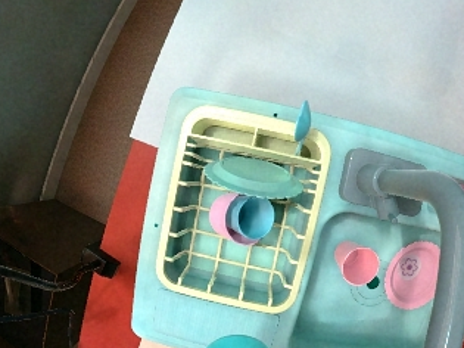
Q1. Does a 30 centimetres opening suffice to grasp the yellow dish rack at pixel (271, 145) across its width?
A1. yes

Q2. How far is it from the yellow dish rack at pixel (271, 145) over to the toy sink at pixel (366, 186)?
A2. about 10.9 centimetres

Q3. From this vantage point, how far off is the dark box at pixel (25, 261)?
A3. about 69.8 centimetres

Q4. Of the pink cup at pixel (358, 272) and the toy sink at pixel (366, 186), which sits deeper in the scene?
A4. the pink cup

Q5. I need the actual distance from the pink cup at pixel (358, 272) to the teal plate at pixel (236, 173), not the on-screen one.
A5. about 18.2 centimetres

